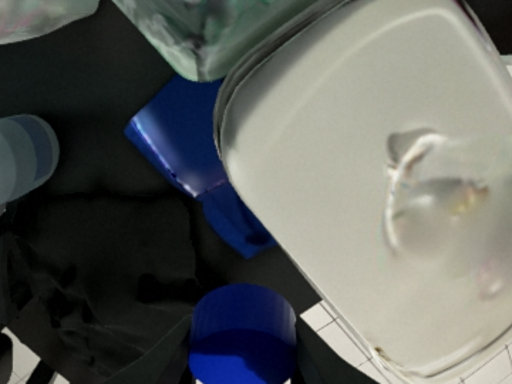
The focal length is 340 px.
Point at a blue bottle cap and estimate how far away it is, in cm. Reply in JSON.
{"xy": [255, 324], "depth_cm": 8.3}
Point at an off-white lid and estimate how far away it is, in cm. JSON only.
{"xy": [420, 93], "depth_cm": 13.4}
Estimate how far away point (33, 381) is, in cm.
63.5
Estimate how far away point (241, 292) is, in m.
0.093
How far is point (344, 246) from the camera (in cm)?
15.7
